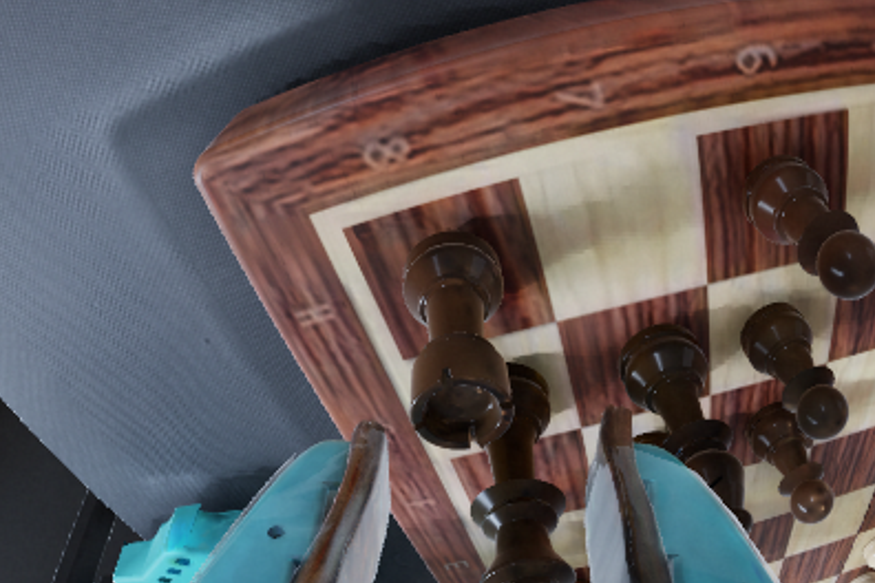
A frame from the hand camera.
What's the sideways correction so the jaws line up with the dark brown rook at [471, 374], in cm? Positive means right. -0.6
What's the sideways correction so the jaws line up with the black pawn at [805, 475], in cm? Count right as positive. +6.9
What's the sideways correction so the jaws line up with the point at [213, 389], in cm? Positive means right. -7.2
What's the sideways correction so the jaws line up with the point at [1, 323], in cm? Use signs: + is right. -13.3
Robot self-check: advance 5 cm in gripper direction; still short of the black pawn at [805, 475]? No
With 20 cm more along my pointing direction, would I still be short of the point at [1, 323]? No
